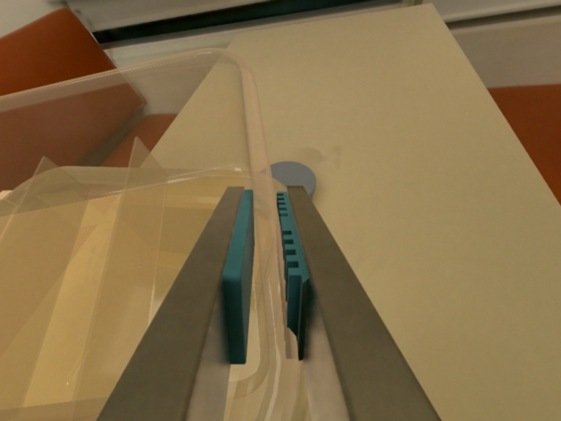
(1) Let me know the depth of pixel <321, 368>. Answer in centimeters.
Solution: 3.2
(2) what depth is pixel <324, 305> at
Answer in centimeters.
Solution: 3.3
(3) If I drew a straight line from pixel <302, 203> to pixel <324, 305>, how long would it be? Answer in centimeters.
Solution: 3.8
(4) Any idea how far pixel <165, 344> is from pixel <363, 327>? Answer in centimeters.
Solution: 2.3
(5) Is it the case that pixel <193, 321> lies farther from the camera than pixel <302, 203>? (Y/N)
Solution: N
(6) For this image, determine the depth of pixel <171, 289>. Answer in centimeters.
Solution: 3.5
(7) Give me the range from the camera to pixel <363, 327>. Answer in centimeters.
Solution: 3.0
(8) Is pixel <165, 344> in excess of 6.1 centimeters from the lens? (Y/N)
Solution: N
